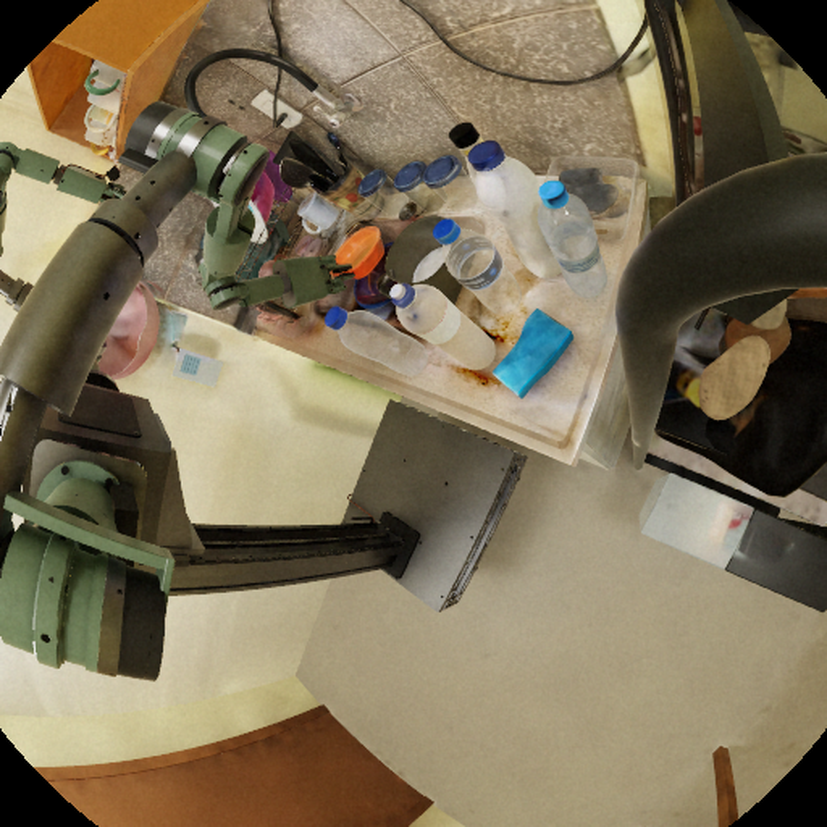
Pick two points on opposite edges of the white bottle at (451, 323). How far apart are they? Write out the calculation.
Actual span ≈ 5.7 cm
Opposite edges: (433, 343), (462, 313)
Span in the image = sqrt((462 - 433)^2 + (343 - 313)^2) = 42 px
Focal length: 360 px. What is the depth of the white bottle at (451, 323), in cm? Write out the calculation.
Distance = focal length * actual span / span in the image = 360 * 5.7 / 42 = 48.9 cm
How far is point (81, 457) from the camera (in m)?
0.28
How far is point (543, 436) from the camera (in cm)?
50.3
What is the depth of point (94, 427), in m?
0.35
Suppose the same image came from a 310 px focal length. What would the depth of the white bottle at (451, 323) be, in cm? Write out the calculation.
Distance = focal length * actual span / span in the image = 310 * 5.7 / 42 = 42.1 cm
